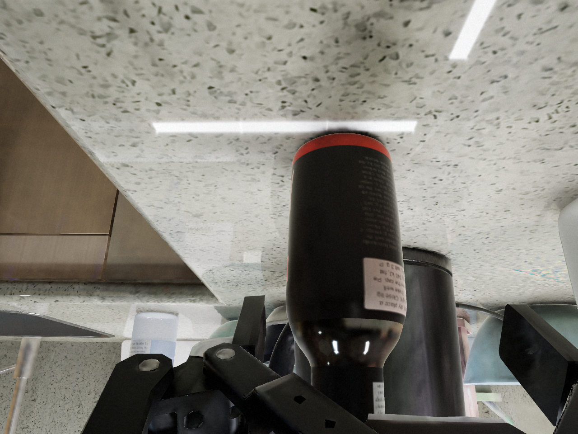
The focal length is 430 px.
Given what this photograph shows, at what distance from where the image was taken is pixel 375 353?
167 mm

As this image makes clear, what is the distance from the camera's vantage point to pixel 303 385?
0.092 meters

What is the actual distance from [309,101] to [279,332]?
444 millimetres

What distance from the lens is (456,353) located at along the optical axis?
0.348 metres

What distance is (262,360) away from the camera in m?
0.135

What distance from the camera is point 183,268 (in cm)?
65.7

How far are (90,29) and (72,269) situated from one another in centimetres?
59.9

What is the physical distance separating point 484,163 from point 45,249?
0.666m

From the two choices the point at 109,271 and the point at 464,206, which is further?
the point at 109,271

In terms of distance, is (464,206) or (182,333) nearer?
(464,206)

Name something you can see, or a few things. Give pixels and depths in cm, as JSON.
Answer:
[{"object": "small dark sauce bottle", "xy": [352, 351], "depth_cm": 16.4}]

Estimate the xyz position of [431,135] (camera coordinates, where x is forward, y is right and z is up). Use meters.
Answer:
(0.199, 0.067, 0.038)

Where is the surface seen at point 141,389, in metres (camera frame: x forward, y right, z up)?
(0.096, -0.033, -0.039)

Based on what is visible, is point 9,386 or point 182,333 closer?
point 182,333

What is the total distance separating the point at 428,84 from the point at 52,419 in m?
1.320

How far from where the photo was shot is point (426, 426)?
0.091m

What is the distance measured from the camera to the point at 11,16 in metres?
0.138

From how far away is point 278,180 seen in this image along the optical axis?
9.60 inches
